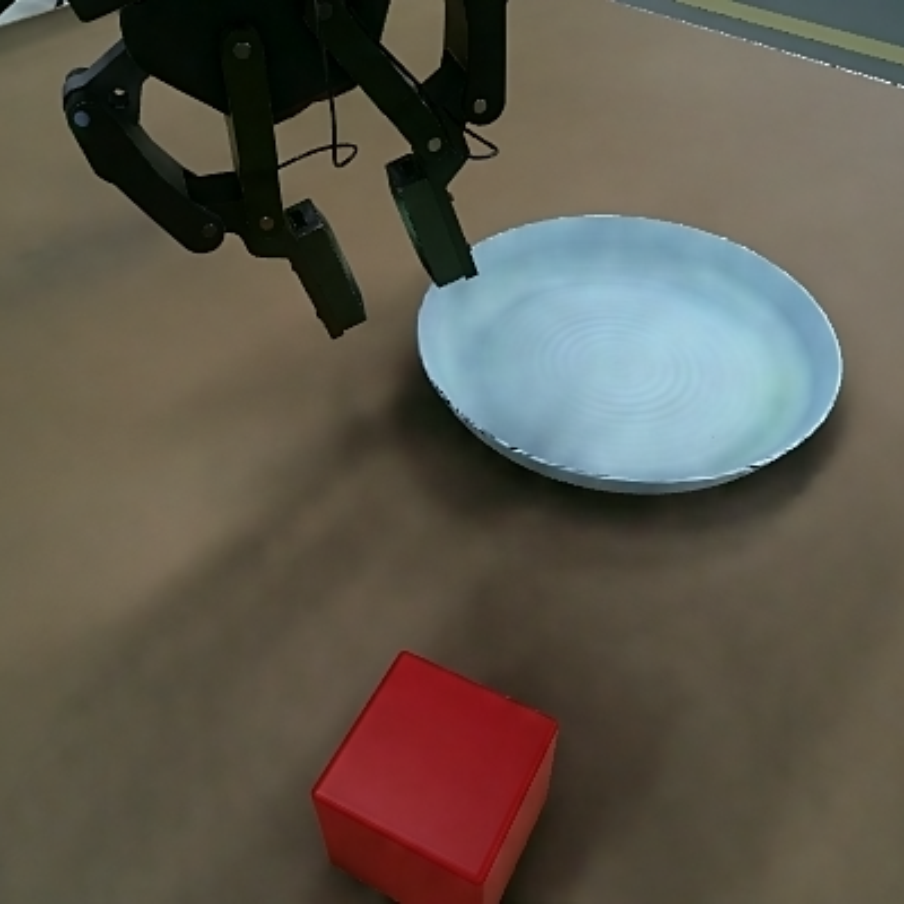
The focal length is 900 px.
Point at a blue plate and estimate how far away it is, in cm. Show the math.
Pixel: (670, 346)
Edges: (416, 335), (840, 374)
Size in the image = √((840 - 416)² + (374 - 335)²) = 426 px
True size ≈ 18.6 cm
Distance = focal length × true size / size in the image = 900 × 18.6 / 426 = 39.3 cm
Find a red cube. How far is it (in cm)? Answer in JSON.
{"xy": [439, 821], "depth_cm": 22.6}
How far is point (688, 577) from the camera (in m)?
0.338
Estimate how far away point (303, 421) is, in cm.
39.7
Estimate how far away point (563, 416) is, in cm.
39.4
